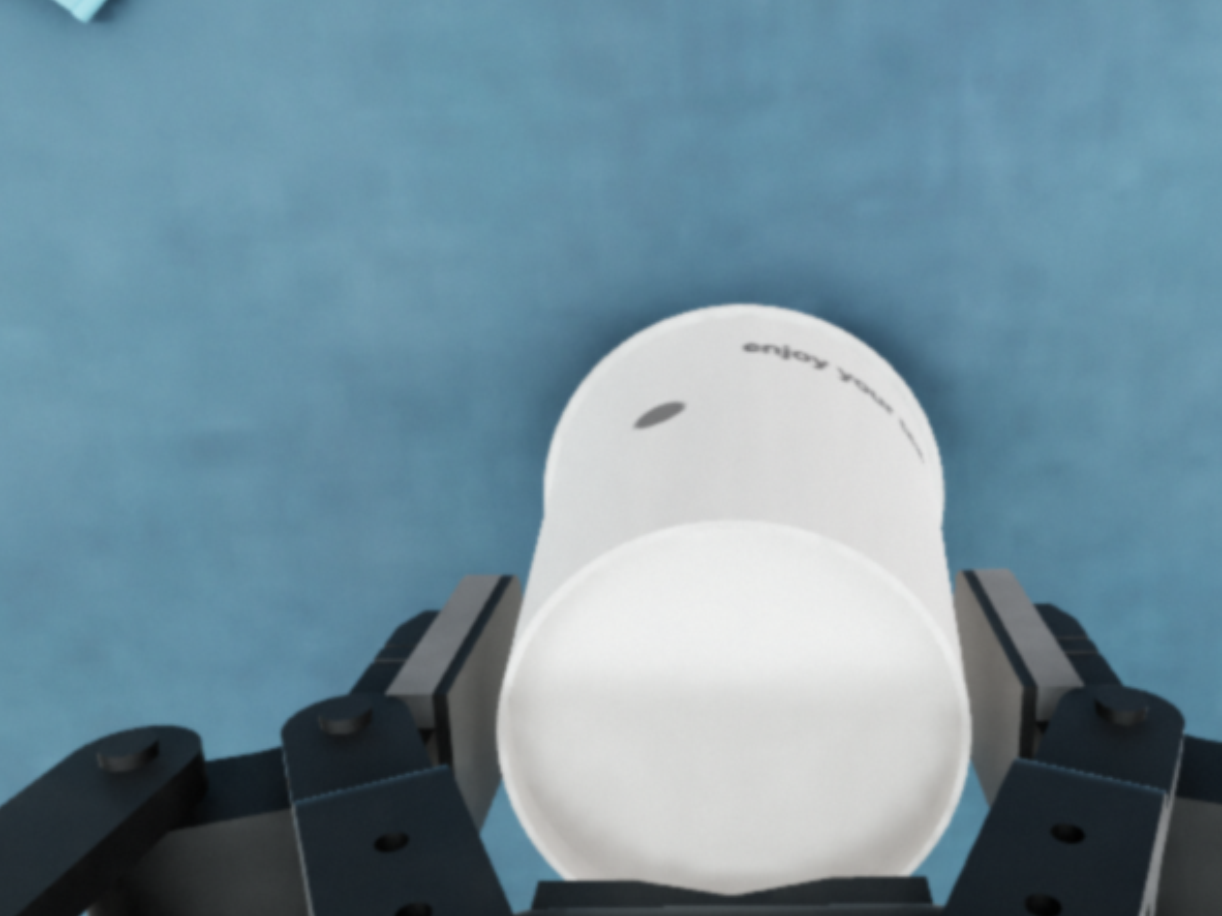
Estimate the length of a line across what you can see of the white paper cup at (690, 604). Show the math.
Physical span ~ 5.1 cm
Edges: (516, 623), (948, 576)
Span in pixels = sqrt((948 - 516)**2 + (623 - 576)**2) = 435 px
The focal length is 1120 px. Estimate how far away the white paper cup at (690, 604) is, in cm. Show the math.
Distance from the camera = focal length * physical span / span in pixels = 1120 * 5.1 / 435 = 13.1 cm
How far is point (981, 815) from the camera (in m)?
0.252
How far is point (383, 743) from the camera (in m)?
0.106
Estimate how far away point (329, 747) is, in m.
0.105
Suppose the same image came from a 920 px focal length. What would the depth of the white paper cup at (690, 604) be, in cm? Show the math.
Distance from the camera = focal length * physical span / span in pixels = 920 * 5.1 / 435 = 10.8 cm
